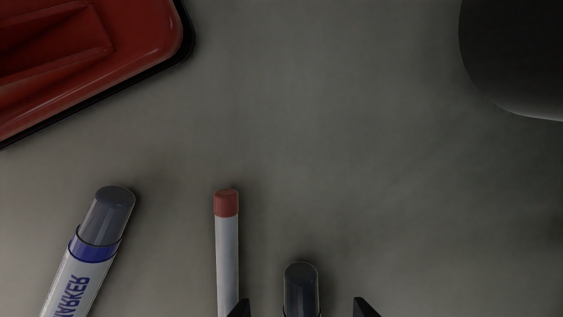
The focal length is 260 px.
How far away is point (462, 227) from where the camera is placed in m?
0.102

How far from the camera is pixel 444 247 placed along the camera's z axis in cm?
10.4

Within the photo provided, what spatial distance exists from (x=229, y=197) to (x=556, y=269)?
13.4cm

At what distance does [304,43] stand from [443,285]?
11.2 cm

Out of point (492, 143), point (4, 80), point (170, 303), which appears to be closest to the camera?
point (4, 80)

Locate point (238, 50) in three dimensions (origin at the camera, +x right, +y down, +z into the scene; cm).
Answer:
(-1.5, -3.7, 8.8)

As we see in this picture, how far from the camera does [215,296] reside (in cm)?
11.4

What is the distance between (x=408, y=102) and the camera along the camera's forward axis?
0.091 m

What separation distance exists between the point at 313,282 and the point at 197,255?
0.049m

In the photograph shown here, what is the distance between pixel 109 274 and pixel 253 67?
0.108 meters

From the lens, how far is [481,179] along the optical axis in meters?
0.097

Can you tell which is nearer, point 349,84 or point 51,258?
point 349,84

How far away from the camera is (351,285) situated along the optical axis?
0.362ft

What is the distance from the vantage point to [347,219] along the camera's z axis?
0.103m

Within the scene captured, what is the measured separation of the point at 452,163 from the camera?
0.096 m

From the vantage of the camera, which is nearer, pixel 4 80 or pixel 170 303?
pixel 4 80

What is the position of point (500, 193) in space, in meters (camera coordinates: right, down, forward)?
(0.083, 0.013, 0.098)
